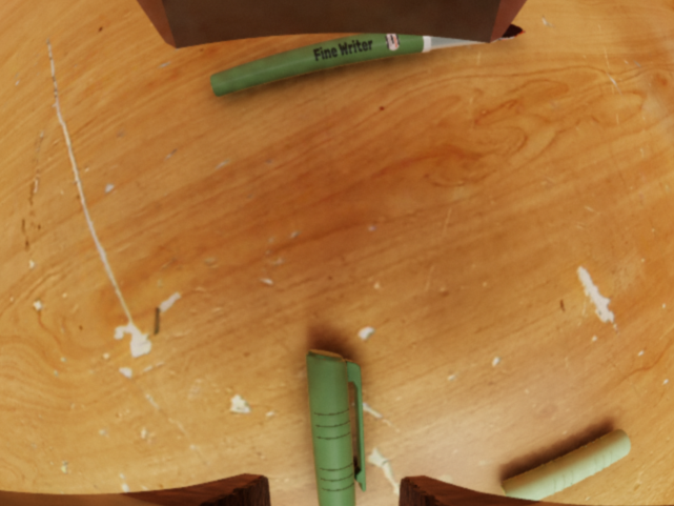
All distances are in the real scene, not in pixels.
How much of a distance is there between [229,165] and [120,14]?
0.372 ft

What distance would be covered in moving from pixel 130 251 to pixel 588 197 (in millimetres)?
177

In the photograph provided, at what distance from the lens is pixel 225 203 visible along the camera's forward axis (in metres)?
0.120

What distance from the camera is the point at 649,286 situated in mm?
114

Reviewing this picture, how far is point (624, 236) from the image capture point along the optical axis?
0.116m

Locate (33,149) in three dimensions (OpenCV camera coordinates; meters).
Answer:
(-0.145, -0.049, 0.125)

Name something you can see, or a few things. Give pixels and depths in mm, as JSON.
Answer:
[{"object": "dark green pen cap", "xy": [323, 369], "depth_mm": 102}, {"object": "light green pen cap", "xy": [590, 456], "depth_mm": 98}]

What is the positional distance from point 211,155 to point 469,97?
9.8cm

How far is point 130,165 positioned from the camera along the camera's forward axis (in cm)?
12.2

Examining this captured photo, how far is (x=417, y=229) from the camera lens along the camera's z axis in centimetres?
11.8

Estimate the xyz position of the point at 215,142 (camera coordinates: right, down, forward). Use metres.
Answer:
(-0.044, -0.040, 0.122)

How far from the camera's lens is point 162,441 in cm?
11.3

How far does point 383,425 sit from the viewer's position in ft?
0.369

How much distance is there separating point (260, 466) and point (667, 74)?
0.901ft

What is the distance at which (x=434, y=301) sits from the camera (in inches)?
4.56
